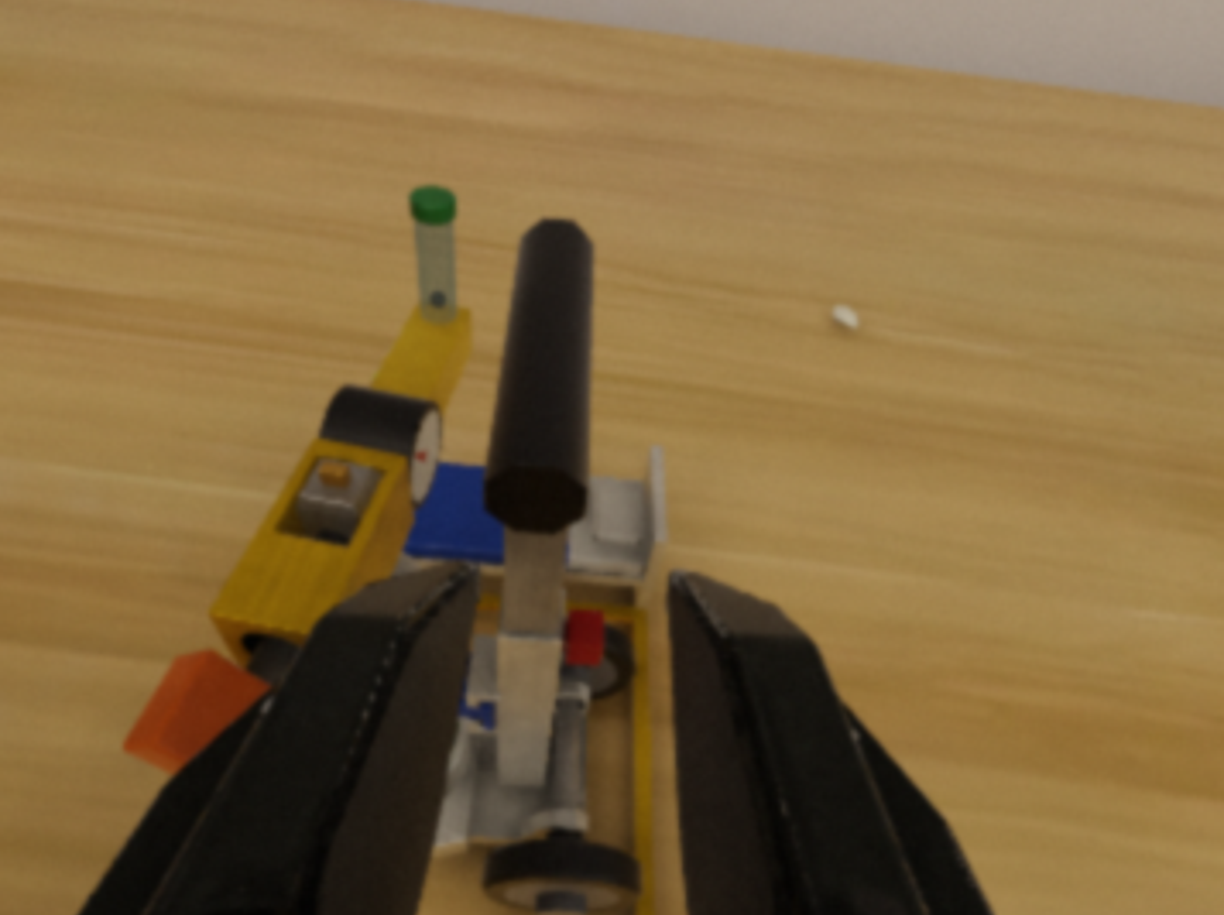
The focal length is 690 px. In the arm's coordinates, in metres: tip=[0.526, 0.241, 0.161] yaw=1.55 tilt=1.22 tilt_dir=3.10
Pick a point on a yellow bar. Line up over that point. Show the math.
Yellow bar: pixel (276, 563)
Going straight down, the gripper lands at: (535, 853)
Gap right in the image ≈ -0.049 m
Gap up in the image ≈ 0.016 m
Image right, in the arm's axes = (cos(yaw), sin(yaw)) = (cos(1.55), sin(1.55)) = (0.021, 1.000)
Image up, in the arm's axes = (-sin(yaw), cos(yaw)) = (-1.000, 0.021)
Move = gap right × image right + gap up × image up = -0.049 × (0.021, 1.000) + 0.016 × (-1.000, 0.021) = (-0.017, -0.049) m
Target = tip + move = (0.526, 0.241) + (-0.017, -0.049) = (0.509, 0.192) m
Length of the move = √((-0.017)² + (-0.049)²) = 0.052 m
Lined up already (within 0.02 m)? 0.052 ≥ 0.02, so no
